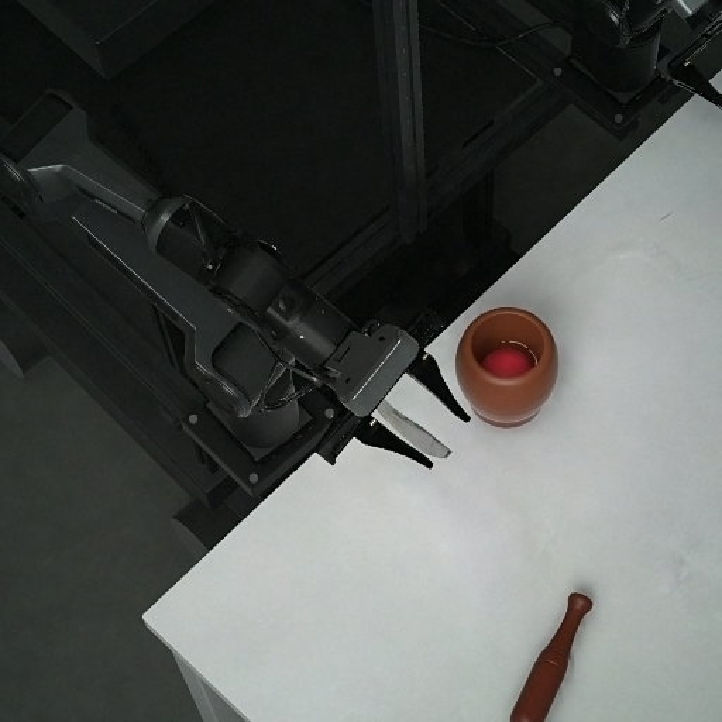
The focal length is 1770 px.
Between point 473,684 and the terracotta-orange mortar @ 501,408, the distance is 27 cm.
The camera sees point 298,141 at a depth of 204 cm.
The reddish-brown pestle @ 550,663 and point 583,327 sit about 38 cm from each other.
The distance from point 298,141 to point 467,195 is 44 cm.
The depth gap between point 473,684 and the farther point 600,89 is 31 cm.
